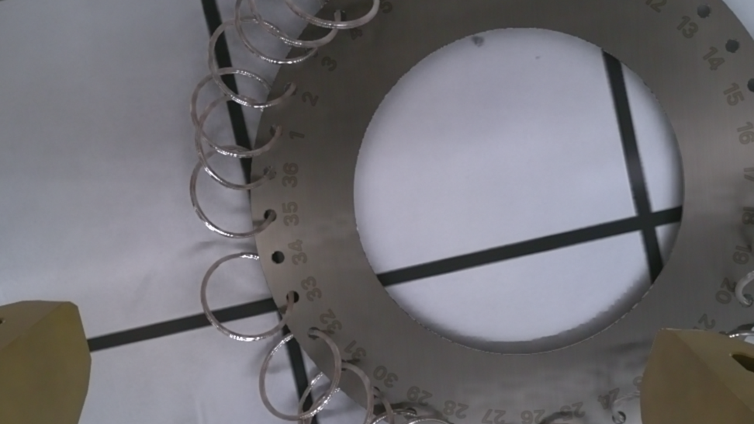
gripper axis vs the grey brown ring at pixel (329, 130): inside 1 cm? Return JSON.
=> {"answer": false}
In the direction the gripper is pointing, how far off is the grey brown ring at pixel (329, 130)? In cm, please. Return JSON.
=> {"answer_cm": 10}
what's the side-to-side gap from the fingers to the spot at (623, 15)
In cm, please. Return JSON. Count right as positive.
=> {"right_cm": 6}
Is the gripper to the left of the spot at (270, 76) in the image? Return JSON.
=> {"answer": false}
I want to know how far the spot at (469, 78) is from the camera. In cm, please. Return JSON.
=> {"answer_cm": 20}
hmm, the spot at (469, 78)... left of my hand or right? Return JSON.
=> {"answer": "right"}
